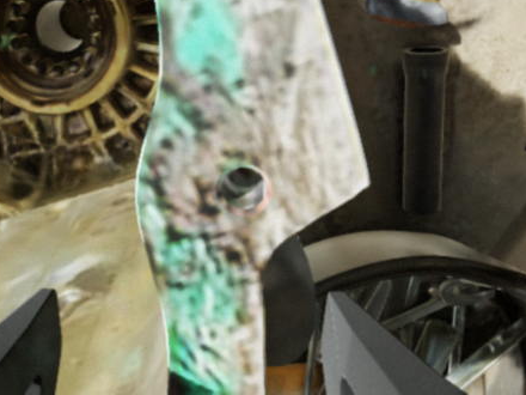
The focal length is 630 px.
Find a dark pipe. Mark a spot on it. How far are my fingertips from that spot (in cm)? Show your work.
Where the fingertips would meet: pixel (192, 316), depth ~ 11.5 cm
Dark pipe: pixel (421, 122), depth ~ 50.5 cm
Forward = object depth - fingertip depth = 50.5 - 11.5 = 39.0 cm
Right of the fingertips ~ 17.7 cm
Down from the fingertips ~ -4.4 cm
Distance = sqrt(forward**2 + right**2 + down**2) = sqrt(39.0**2 + 17.7**2 + (-4.4)**2) = 43.1 cm
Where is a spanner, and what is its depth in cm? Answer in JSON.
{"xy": [446, 285], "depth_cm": 45.7}
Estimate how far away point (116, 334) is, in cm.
23.0
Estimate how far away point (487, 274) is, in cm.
41.5
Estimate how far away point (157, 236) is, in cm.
9.6
